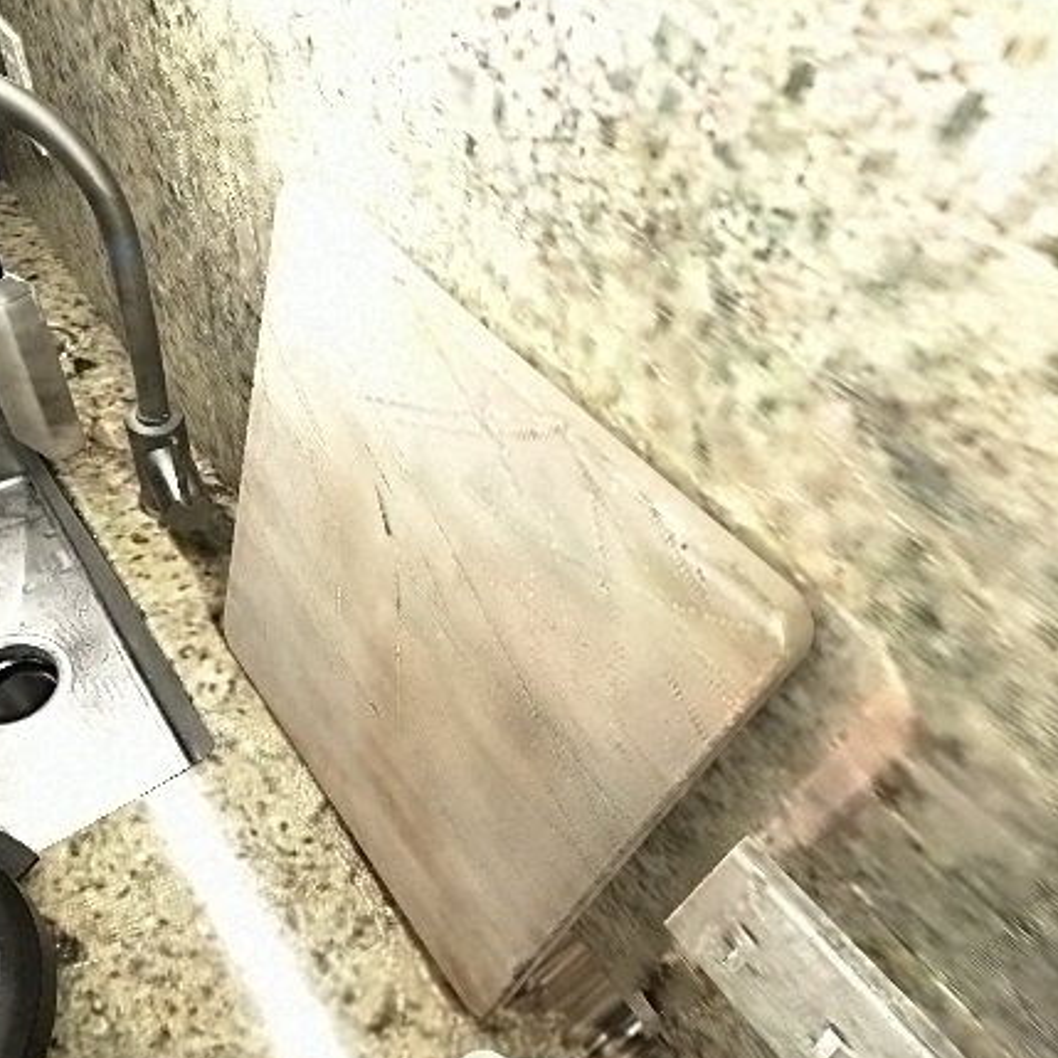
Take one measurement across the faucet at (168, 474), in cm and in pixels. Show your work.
Real size ≈ 9.7 cm
Edge pixels: (150, 419), (187, 530)
Apparent size = √((187 − 150)² + (530 − 419)²) = 117 px
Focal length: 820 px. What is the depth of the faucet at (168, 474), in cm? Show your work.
Depth = focal length × real size / apparent size = 820 × 9.7 / 117 = 68.0 cm
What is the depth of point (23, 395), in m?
0.72
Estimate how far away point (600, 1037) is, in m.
0.53
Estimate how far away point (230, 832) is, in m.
0.58
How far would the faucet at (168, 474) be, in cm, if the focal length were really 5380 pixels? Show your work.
Depth = focal length × real size / apparent size = 5380 × 9.7 / 117 = 446.0 cm
